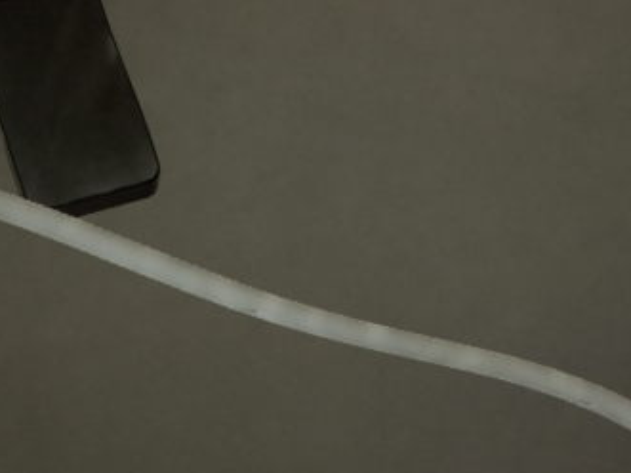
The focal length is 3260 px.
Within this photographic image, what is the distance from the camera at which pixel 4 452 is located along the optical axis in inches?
39.28

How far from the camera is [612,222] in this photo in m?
1.095

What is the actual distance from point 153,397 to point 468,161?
0.133 m

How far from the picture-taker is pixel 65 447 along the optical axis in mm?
1007

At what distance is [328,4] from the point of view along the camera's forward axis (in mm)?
1034

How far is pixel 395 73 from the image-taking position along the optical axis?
104.8 centimetres

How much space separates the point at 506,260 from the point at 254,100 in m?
0.109

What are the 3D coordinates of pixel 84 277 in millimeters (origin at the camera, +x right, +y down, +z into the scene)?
(-71, 13, 1004)

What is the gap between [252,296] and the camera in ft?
1.304

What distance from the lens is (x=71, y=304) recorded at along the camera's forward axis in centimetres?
100.3

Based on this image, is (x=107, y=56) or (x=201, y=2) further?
(x=201, y=2)

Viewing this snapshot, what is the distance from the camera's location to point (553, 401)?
42.99 inches

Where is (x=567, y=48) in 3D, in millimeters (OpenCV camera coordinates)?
(83, -62, 1078)

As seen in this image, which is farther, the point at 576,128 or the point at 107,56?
the point at 576,128

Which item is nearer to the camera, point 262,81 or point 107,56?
point 107,56

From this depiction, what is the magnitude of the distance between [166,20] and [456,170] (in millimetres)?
117

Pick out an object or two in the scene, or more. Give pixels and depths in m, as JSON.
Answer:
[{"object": "white iron power cord", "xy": [534, 376], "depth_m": 0.418}]

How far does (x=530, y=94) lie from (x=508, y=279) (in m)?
0.061
